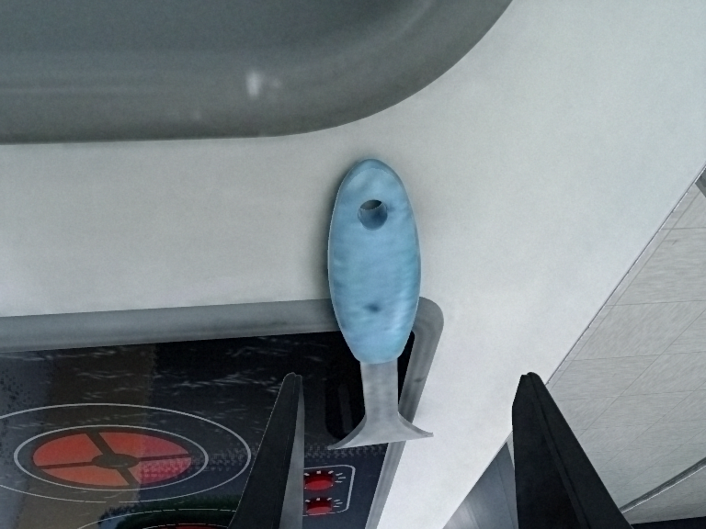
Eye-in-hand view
From the camera, how far is the spatula at (374, 281) in centimetres? Digits only.
10.5
Which of these is closer to the viewer: the surface at (345, 456) or the surface at (176, 130)?
surface at (176, 130)
So how far away from us is the surface at (409, 60) in this picture in centimetres? Digits only.
7.5
distance camera the surface at (248, 381)
(Unit: centimetres) Digits only.
14.6
Say the depth of the surface at (101, 216). (Unit: centimetres) Digits only.
9.9
Estimate how far from the lens the surface at (133, 506) is. (Unit: centimetres) Digits only.
21.9
